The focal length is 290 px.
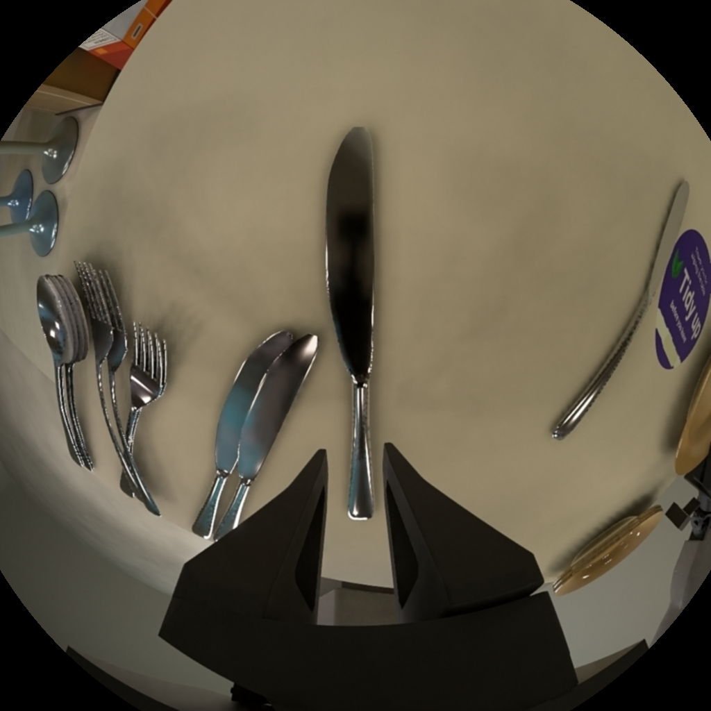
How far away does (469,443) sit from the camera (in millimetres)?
156

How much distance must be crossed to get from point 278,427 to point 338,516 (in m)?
0.092

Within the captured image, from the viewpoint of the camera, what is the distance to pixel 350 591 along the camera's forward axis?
1.093ft

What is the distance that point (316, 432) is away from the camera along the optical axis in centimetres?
15.0

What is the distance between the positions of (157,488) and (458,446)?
234 millimetres

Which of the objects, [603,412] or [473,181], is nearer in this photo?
[473,181]

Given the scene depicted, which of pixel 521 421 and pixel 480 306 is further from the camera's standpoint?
pixel 521 421

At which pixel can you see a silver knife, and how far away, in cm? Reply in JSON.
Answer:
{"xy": [350, 198], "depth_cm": 9.9}

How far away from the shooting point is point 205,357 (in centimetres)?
13.1

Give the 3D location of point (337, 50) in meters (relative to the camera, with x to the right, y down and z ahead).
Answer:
(-0.008, -0.131, 0.072)

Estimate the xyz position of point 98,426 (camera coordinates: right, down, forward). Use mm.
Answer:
(-201, 56, 155)

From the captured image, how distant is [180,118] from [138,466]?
23.5 centimetres

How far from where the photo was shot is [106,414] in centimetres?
13.0

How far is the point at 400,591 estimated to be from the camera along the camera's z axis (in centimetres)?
7.0

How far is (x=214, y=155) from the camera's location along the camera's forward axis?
0.092 metres

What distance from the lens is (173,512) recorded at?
0.637ft

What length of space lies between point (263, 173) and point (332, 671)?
14.7 centimetres
